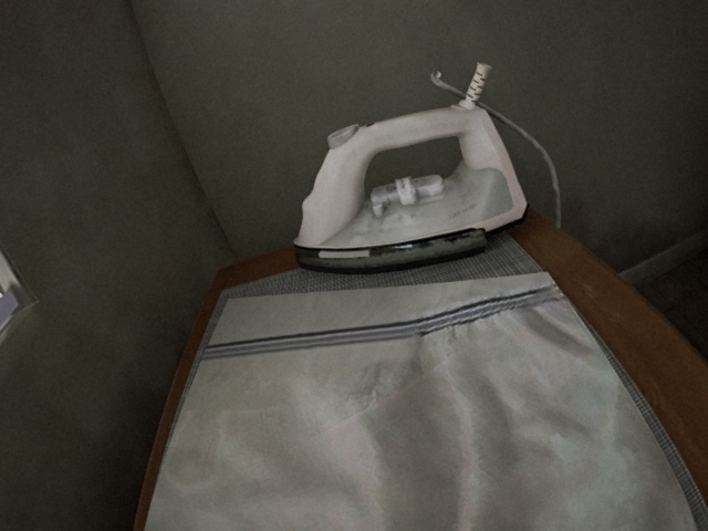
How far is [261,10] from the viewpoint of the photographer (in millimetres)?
416

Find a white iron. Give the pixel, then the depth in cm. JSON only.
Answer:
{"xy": [404, 216], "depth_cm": 29.6}

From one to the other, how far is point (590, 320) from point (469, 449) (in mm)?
132

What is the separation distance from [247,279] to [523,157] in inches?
23.45

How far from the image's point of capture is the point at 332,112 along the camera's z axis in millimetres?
530

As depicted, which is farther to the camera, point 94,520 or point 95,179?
point 95,179

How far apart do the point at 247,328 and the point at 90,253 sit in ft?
0.624

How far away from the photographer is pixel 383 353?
0.227 metres

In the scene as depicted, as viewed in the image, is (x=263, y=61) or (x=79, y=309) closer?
(x=79, y=309)

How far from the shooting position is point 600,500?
0.095 m

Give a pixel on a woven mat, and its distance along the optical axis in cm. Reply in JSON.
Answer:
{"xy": [499, 257], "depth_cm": 28.1}

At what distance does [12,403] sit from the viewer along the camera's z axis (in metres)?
0.125

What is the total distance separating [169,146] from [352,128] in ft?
1.259

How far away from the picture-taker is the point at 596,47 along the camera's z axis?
1.524ft

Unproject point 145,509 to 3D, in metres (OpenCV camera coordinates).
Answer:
(-0.148, 0.173, 0.150)

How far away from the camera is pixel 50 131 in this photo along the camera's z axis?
0.692ft

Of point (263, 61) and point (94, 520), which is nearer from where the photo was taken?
point (94, 520)

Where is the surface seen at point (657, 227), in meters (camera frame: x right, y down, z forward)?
(1.021, -0.128, 0.746)

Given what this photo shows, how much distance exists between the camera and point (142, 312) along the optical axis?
0.324 metres
